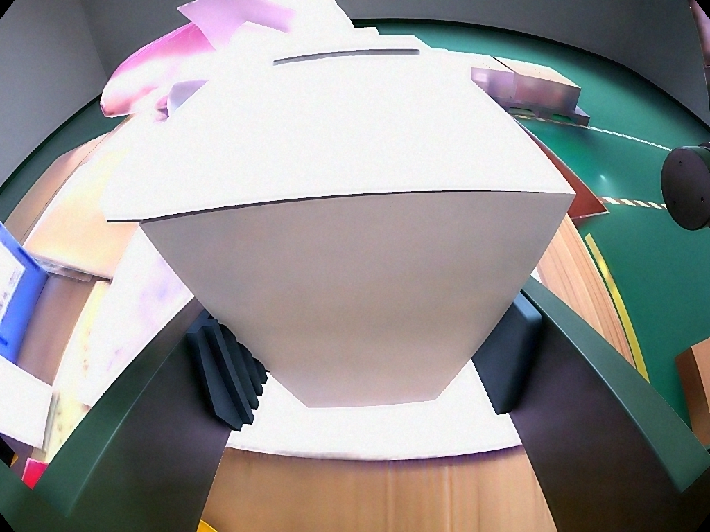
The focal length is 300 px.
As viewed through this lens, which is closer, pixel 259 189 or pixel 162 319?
pixel 259 189

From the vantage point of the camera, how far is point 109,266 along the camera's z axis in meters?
0.20

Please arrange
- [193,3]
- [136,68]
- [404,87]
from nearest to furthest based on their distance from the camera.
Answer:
[404,87] → [193,3] → [136,68]

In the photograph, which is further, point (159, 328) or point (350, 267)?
point (159, 328)

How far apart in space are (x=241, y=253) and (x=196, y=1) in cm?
24.3

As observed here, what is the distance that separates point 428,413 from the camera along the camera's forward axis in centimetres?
12.6

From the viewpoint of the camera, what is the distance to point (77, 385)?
13.3 centimetres

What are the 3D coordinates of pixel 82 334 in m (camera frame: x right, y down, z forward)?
(-0.215, 0.055, 0.161)

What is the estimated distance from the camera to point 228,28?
0.632 feet

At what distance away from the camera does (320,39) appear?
3.24 inches

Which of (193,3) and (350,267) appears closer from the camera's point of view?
(350,267)

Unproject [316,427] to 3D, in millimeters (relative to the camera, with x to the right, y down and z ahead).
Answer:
(-18, 76, 125)

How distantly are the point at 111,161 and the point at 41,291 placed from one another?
0.24 metres

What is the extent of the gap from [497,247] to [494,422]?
127 mm

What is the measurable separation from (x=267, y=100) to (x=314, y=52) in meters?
0.03

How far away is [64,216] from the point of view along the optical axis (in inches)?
10.46

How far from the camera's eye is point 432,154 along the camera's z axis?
0.097 feet

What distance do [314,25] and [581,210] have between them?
2.918 ft

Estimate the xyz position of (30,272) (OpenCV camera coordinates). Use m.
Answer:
(-0.342, 0.007, 0.178)

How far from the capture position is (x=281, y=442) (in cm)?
12.1

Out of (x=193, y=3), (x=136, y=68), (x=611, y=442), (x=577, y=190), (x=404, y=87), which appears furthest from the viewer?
(x=577, y=190)

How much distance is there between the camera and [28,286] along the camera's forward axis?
17.4cm

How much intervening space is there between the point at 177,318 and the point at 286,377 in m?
0.03
